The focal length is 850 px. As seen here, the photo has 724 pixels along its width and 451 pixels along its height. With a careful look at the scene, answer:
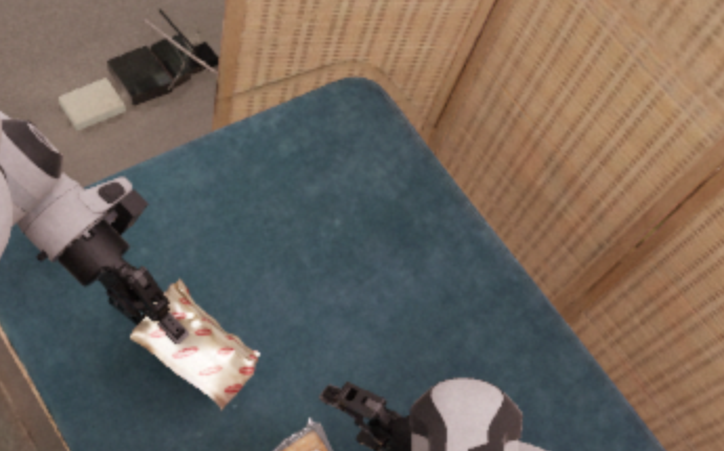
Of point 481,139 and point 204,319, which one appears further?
point 481,139

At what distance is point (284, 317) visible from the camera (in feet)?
3.941

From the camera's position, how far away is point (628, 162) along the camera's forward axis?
4.911 ft

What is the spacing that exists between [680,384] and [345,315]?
0.769 meters

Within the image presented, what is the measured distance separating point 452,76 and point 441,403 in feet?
3.576

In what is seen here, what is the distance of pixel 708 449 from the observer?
1625 millimetres

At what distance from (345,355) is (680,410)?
810mm

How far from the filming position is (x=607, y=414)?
4.013 ft

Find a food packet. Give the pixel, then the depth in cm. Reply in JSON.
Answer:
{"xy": [194, 361], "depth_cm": 102.5}

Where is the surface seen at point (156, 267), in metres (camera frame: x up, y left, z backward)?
(-0.060, 0.294, -1.202)

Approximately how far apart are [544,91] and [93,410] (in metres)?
0.979

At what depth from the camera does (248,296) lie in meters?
1.207

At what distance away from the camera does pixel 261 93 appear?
164.2cm

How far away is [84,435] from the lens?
1069 millimetres

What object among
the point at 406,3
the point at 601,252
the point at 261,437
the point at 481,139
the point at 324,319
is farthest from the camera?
the point at 481,139

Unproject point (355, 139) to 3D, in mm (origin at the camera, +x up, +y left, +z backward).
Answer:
(137, 10, -1376)

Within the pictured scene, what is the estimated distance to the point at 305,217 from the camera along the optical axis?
1.288m

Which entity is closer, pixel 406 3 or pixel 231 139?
pixel 231 139
